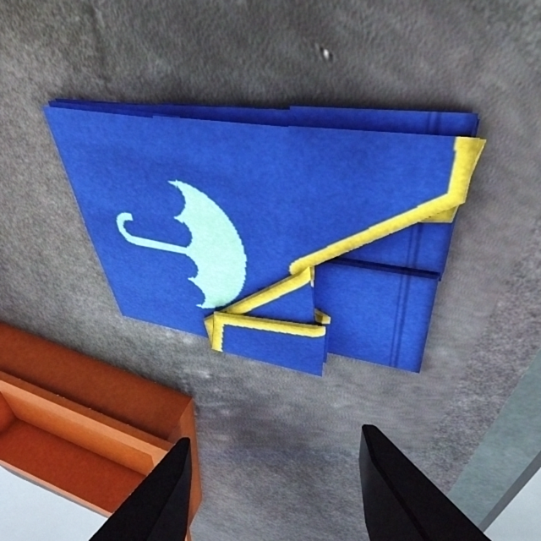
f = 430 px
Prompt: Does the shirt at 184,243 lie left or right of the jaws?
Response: left

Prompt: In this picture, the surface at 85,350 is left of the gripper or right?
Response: left

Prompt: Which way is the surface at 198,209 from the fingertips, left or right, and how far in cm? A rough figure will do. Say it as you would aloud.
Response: four centimetres to the left

